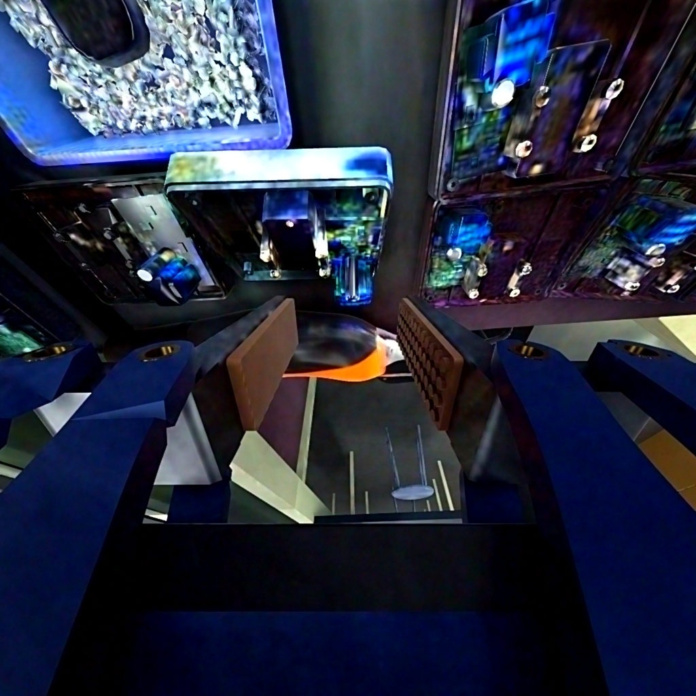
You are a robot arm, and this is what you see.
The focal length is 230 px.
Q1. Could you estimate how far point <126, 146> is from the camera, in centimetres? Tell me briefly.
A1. Depth: 9.9 centimetres.

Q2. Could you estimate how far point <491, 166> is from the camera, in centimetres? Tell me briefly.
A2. Depth: 11.7 centimetres.

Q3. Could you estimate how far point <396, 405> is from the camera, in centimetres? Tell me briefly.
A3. Depth: 170.2 centimetres.

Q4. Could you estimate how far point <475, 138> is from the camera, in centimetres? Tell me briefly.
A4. Depth: 11.0 centimetres.

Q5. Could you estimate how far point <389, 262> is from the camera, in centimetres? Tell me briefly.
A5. Depth: 17.1 centimetres.

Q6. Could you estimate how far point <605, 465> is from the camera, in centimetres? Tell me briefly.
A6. Depth: 2.0 centimetres.

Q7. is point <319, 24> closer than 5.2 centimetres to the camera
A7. nope

